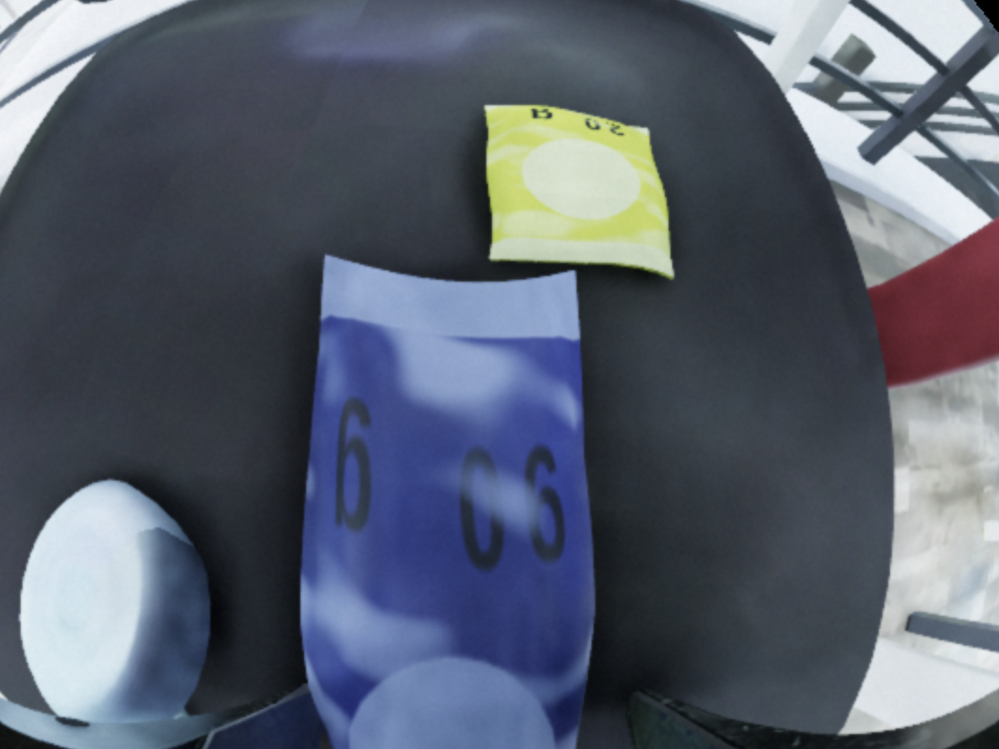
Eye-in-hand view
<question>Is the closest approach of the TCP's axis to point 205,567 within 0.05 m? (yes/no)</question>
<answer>no</answer>
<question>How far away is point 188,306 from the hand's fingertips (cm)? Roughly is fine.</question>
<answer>15 cm</answer>
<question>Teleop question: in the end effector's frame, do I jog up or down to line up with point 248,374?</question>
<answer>up</answer>
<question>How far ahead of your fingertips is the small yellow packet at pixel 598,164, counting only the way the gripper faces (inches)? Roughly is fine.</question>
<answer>3 in</answer>
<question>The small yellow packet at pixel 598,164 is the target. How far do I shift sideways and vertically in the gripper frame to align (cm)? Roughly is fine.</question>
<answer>4 cm to the right / 14 cm up</answer>
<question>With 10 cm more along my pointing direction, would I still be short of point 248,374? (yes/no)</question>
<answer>no</answer>
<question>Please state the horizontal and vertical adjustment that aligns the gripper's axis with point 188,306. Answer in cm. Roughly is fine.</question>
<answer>10 cm to the left / 10 cm up</answer>
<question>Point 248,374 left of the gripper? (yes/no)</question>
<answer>yes</answer>
